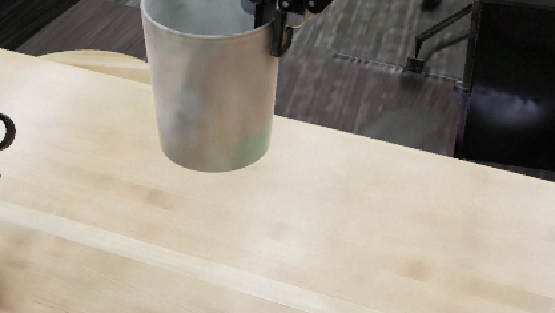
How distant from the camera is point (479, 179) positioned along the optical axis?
1041 millimetres

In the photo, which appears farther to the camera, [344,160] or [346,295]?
[344,160]

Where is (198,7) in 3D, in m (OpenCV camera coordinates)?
(-0.058, -0.110, 0.729)

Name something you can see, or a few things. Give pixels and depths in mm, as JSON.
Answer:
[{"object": "white cup", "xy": [183, 28], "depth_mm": 732}]

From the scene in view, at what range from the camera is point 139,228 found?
974 mm

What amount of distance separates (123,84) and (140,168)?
176 mm

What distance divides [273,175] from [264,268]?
147 mm

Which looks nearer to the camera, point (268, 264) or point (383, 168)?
point (268, 264)

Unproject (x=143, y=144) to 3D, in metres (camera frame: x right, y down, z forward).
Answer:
(-0.148, -0.013, 1.092)

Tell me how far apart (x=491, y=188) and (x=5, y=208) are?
0.499m

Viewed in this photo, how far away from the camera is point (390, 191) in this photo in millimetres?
1023

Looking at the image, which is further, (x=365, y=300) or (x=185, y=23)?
(x=365, y=300)

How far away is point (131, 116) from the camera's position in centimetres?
113.7

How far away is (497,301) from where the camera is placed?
88.9 cm

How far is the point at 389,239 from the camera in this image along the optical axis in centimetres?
96.1

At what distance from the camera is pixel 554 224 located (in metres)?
0.979

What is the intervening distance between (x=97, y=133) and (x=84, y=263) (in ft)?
0.711

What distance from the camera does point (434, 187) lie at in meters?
1.029
